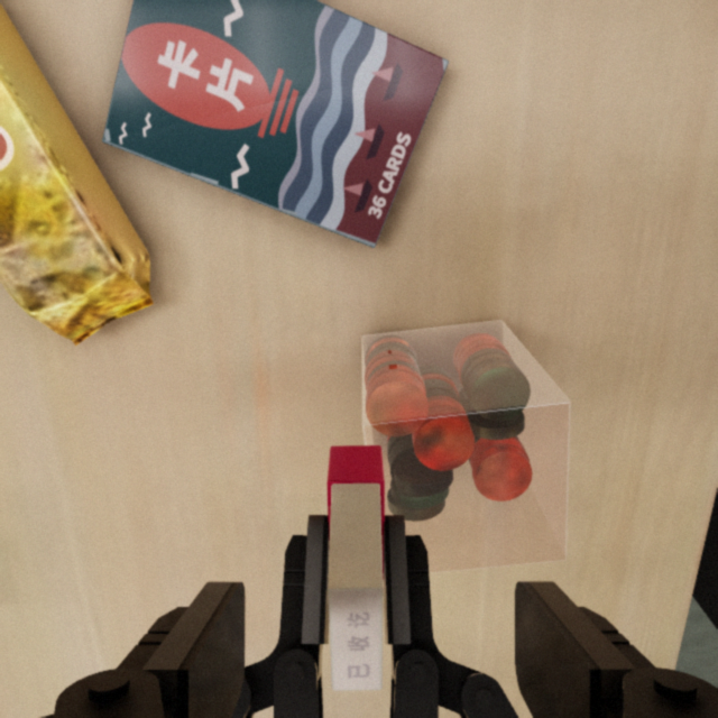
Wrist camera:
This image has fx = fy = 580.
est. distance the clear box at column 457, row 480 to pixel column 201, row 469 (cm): 19.5
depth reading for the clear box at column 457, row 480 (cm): 24.1
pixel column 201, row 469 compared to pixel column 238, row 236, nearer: pixel column 238, row 236
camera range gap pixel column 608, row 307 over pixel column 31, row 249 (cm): 5.8
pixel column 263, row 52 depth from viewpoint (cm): 27.1
